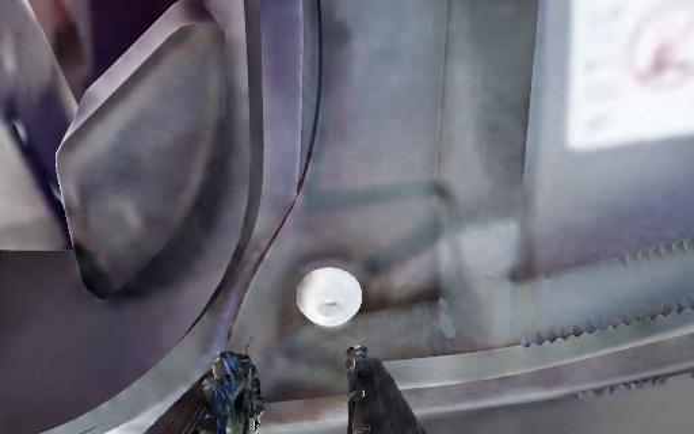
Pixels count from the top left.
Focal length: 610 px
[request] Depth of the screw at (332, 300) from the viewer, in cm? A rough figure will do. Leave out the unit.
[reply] 10
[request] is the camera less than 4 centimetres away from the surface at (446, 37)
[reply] No.
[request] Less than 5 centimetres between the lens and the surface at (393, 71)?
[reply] No.
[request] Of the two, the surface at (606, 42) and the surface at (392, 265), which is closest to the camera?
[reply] surface at (606, 42)
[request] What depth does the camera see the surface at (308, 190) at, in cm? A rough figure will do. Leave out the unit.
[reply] 10
